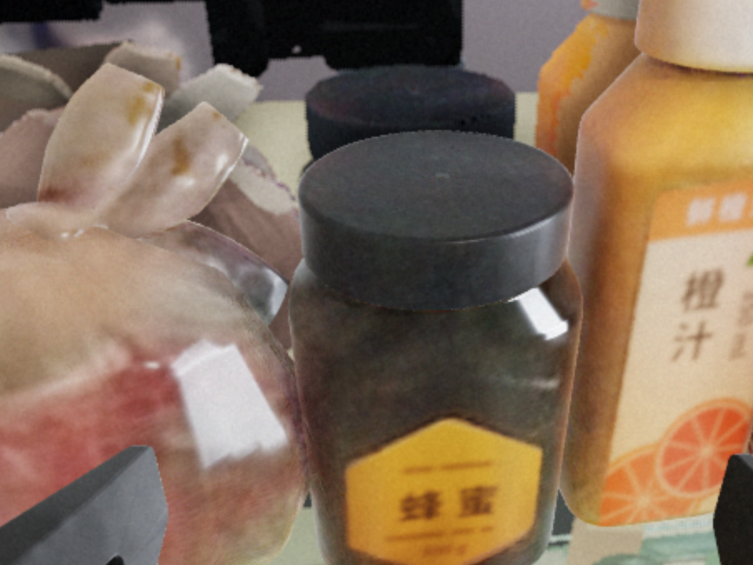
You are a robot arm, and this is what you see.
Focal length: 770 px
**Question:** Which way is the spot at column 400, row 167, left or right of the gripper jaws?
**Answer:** left

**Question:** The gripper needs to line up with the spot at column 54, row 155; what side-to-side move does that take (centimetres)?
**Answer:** left: 9 cm

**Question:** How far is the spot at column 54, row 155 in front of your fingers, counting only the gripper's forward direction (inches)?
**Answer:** approximately 4 in

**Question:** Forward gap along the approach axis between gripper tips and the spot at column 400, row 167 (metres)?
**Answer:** approximately 0.10 m

